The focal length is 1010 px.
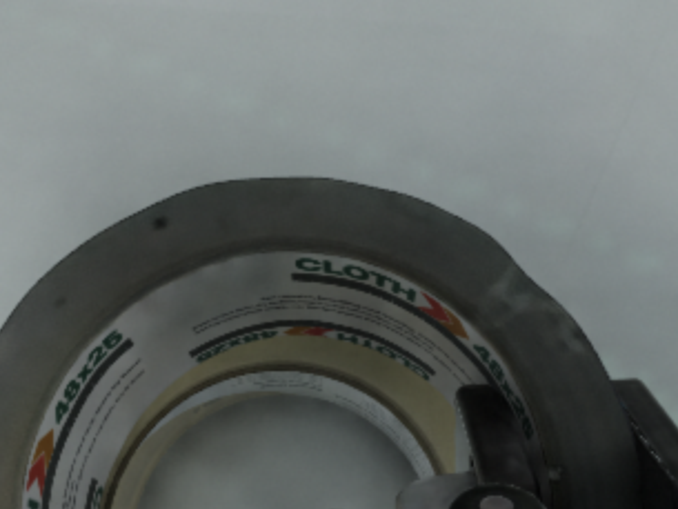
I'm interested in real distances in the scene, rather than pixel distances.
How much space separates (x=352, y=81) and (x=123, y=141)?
0.224 feet

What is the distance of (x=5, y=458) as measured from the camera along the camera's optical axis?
0.14m

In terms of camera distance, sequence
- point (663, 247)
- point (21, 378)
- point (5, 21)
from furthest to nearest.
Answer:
point (5, 21)
point (663, 247)
point (21, 378)

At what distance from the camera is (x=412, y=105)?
29.5cm

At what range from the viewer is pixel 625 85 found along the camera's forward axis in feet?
0.98

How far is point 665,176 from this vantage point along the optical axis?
288 mm

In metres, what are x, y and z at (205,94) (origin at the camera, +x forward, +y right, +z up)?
(0.295, -0.039, 0.046)

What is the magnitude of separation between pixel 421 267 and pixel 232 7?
0.17 meters

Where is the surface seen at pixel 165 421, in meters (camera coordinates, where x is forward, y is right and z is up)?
(0.241, -0.041, -0.040)

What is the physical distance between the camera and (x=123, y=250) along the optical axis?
0.16 meters

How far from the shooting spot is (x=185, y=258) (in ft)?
0.51

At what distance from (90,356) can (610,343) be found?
0.16 metres

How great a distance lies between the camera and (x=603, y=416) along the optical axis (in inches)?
5.81

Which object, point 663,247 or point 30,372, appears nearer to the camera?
point 30,372

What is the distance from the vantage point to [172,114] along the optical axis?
29.3 cm

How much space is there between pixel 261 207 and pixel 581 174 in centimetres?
15.3

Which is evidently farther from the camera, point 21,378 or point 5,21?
point 5,21

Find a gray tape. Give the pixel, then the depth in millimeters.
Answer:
(30, 423), 147 millimeters
